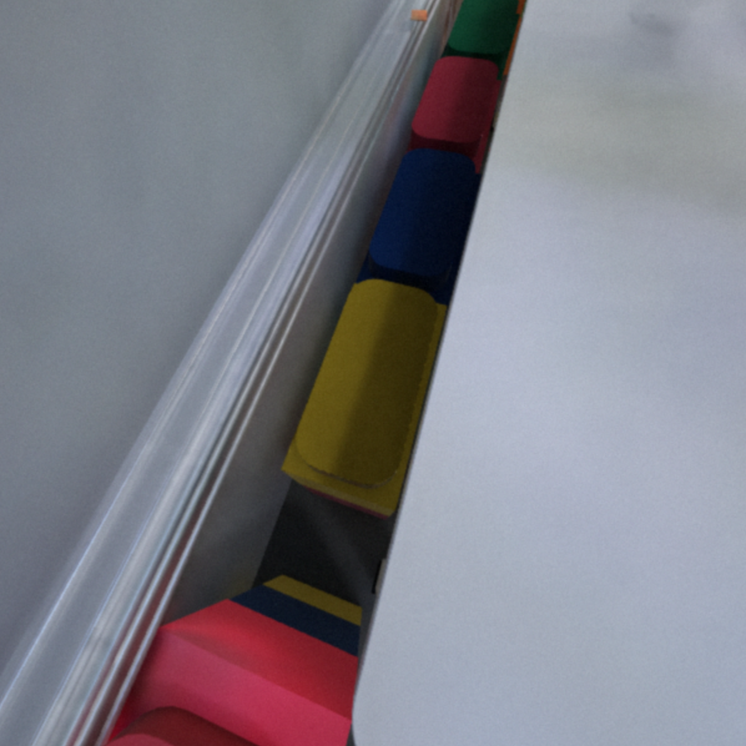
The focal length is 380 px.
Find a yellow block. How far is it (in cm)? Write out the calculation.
Pixel: (376, 372)
Endpoints: (335, 496), (411, 286)
Span in pixels = √((411 - 335)² + (496 - 286)²) = 223 px
True span ≈ 29.8 cm
Distance = focal length × true span / span in pixels = 380 × 29.8 / 223 = 50.8 cm
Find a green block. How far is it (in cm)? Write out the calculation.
Pixel: (493, 16)
Endpoints: (456, 19), (512, 40)
Span in pixels = √((512 - 456)² + (40 - 19)²) = 60 px
True span ≈ 14.7 cm
Distance = focal length × true span / span in pixels = 380 × 14.7 / 60 = 93.1 cm
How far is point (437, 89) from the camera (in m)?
0.763
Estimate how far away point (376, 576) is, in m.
0.665
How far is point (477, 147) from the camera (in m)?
0.709
